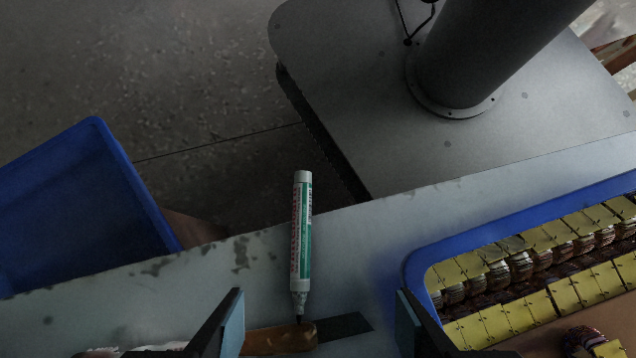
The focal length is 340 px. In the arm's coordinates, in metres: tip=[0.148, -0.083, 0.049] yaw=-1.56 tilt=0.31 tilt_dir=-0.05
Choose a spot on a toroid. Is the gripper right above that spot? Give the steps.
Toroid: at (500, 330)
Where the gripper would land: (317, 292)
Error right in the picture ≈ 0.134 m
Error up in the picture ≈ -0.023 m
Picture right, in the arm's axes = (cos(yaw), sin(yaw)) = (cos(-1.56), sin(-1.56)) = (0.011, -1.000)
Picture up, in the arm's axes = (-sin(yaw), cos(yaw)) = (1.000, 0.011)
Move = error right × picture right + error up × picture up = 0.134 × (0.011, -1.000) + (-0.023) × (1.000, 0.011) = (-0.022, -0.134) m
Goal = tip + move = (0.148, -0.083) + (-0.022, -0.134) = (0.126, -0.217) m
Distance to move = √((-0.022)² + (-0.134)²) = 0.136 m
Lined up (within 0.02 m)? 0.136 ≥ 0.02, so no
